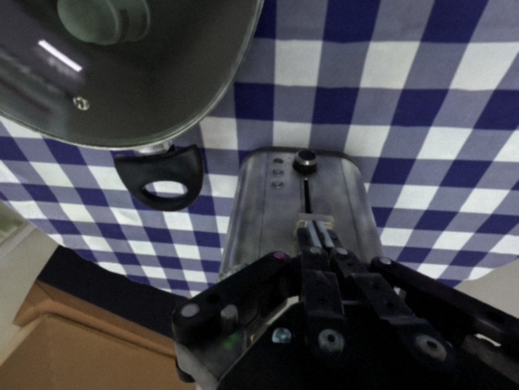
Projected onto the approach axis, the distance from the fingertips to the black pot at pixel [178, 163] comes to 0.050 metres.
Aiming the tool tip at the black pot at pixel [178, 163] without moving forward requires 0.105 metres left and 0.036 metres up.
I need to move sideways to line up with pixel [229, 126], and the move is 0.078 metres left.
According to the wrist camera, pixel [313, 164] sits relative to the claw's center line at 0.026 metres up.
Pixel [375, 103] is located 0.177 metres from the end effector's fingertips.
